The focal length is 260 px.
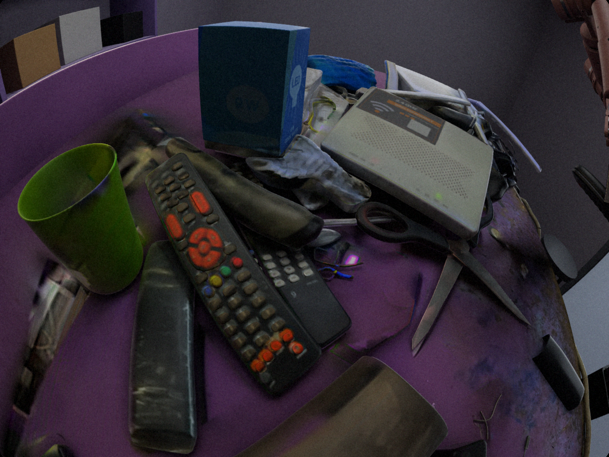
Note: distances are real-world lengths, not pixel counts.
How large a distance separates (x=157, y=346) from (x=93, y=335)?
0.199 feet

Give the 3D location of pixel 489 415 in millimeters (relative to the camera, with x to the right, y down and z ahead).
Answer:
(139, 141, 124)

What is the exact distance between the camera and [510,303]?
19.3 centimetres

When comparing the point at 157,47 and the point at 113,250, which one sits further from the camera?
the point at 157,47

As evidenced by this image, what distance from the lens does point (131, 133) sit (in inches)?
12.43

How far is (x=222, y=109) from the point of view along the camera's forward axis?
0.210m

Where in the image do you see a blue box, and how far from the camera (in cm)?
(247, 54), 16.9 cm

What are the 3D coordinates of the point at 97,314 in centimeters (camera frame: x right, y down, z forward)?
(-15.2, 6.3, 14.2)

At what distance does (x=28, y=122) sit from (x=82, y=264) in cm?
32.9

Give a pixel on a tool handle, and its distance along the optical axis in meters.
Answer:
(227, 191), 0.194 meters

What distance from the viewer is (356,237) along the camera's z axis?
231 millimetres

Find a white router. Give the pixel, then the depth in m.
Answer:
(369, 144), 0.244 m

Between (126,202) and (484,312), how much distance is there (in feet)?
0.983

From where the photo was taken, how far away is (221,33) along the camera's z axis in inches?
6.22

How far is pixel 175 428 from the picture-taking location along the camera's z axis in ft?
0.325

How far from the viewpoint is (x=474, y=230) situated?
200 mm

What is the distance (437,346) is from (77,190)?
29.8 cm

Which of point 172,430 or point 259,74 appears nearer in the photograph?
point 172,430

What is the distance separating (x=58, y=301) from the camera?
13.7cm

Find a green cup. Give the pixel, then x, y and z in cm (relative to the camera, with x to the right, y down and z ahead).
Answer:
[88, 215], at (-11.5, -0.7, 10.5)

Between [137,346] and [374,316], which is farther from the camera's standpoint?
[374,316]
